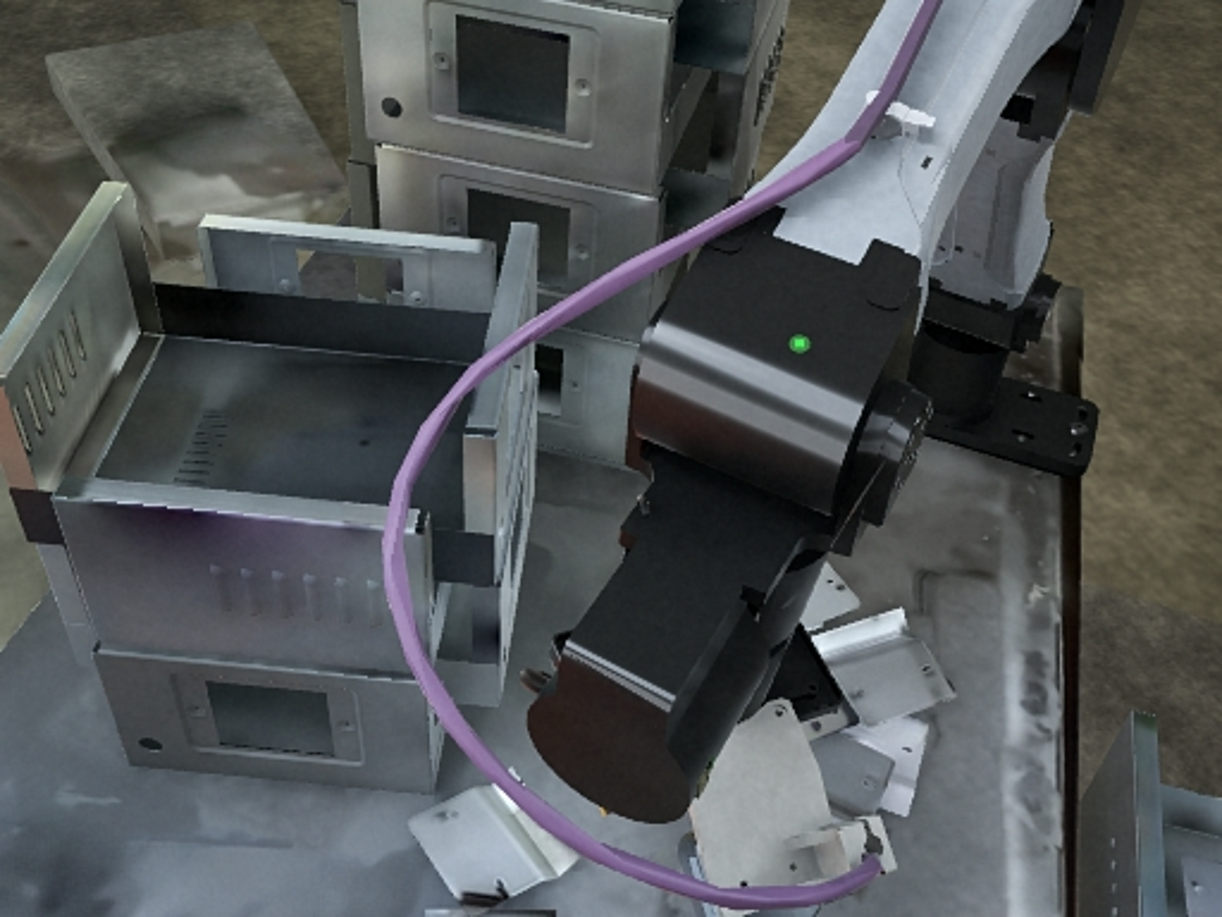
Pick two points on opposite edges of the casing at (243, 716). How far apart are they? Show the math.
True size ≈ 15.8 cm
Endpoints: (107, 703), (443, 736)
Size in the image = sqrt((443 - 107)^2 + (736 - 703)^2) = 338 px
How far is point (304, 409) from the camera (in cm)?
65.9
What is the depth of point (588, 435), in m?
0.77
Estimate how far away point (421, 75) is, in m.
0.64
